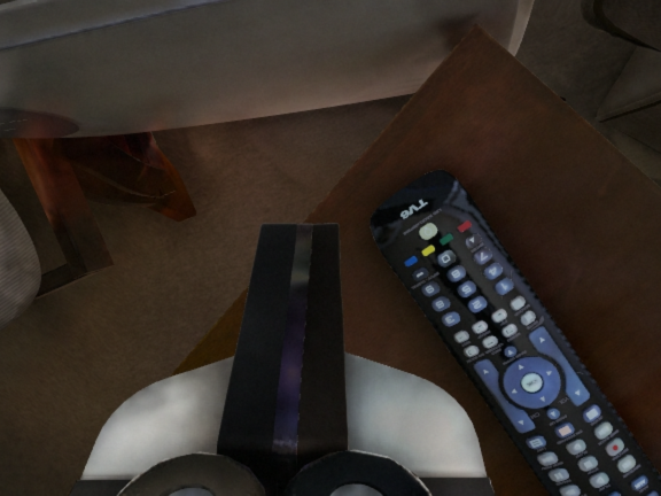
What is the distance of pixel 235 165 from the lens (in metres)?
0.93

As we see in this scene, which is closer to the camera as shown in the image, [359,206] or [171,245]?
[359,206]

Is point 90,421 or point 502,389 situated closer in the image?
point 502,389

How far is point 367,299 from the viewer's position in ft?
1.00

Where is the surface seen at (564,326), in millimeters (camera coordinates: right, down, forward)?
(116, 39, 280)

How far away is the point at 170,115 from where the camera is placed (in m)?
0.47

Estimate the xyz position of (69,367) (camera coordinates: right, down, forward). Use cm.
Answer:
(-51.9, 23.8, 111.2)

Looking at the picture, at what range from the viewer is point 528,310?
0.26 metres

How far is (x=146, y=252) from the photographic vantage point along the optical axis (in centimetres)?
101.1

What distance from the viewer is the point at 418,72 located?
0.41m

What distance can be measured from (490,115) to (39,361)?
1.13 meters

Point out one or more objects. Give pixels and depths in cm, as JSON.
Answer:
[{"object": "black remote", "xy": [595, 456], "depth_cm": 25.9}]

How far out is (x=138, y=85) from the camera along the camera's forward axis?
338 mm

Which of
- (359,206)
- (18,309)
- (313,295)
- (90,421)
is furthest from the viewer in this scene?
(90,421)

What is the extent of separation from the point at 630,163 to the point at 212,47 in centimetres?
20.5

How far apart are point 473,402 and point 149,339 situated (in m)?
0.86

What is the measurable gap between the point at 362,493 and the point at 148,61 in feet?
0.95

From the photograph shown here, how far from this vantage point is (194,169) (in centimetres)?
95.3
